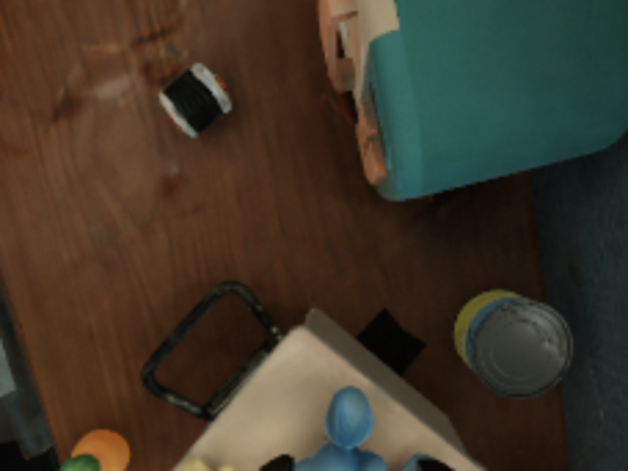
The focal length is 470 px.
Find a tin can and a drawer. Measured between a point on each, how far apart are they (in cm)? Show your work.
Tin can: at (510, 351), depth ≈ 29.5 cm
Drawer: at (183, 326), depth ≈ 30.5 cm
Offset in the image plane ≈ 21.2 cm
Depth offset = 30.5 − 29.5 = 1.0 cm
Straight-line distance = √(offset in the image plane² + depth offset²) = √(21.2² + 1.0²) = 21.2 cm
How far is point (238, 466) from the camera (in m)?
0.25
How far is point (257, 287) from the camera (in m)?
0.34
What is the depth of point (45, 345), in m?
0.35
